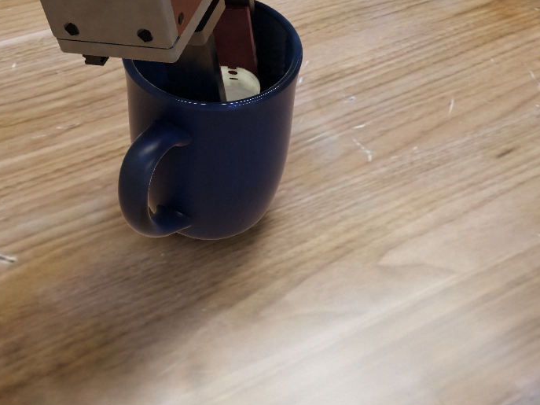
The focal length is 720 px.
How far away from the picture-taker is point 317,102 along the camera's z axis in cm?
45.8

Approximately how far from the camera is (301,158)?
427mm

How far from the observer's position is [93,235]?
380 millimetres

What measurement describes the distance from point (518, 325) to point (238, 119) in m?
0.179

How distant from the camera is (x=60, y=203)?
0.392 meters

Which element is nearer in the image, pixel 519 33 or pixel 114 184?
pixel 114 184

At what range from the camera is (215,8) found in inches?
10.42

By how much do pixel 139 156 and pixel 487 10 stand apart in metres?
0.344

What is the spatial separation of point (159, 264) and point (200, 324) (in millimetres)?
41

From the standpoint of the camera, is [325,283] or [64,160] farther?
[64,160]

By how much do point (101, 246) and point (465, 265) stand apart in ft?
0.632

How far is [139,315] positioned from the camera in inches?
13.89

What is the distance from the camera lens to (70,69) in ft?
1.511

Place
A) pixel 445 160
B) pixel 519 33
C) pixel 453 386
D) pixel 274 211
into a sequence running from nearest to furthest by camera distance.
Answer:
pixel 453 386
pixel 274 211
pixel 445 160
pixel 519 33

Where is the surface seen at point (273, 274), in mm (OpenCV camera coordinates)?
(2, 37, 374)

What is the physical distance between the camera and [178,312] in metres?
0.356

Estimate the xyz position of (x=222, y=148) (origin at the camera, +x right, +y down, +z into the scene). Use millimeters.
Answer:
(-21, -24, 314)
